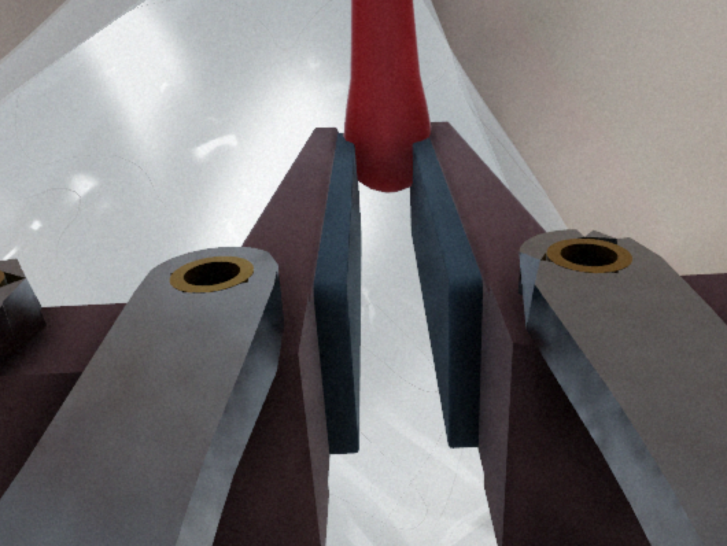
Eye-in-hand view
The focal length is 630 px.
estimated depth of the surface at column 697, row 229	5.4 inches
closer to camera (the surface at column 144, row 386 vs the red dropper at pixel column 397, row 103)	The surface at column 144, row 386
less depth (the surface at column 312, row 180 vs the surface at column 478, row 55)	The surface at column 312, row 180
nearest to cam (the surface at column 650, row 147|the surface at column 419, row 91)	The surface at column 419, row 91
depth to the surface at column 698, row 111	5.0 inches
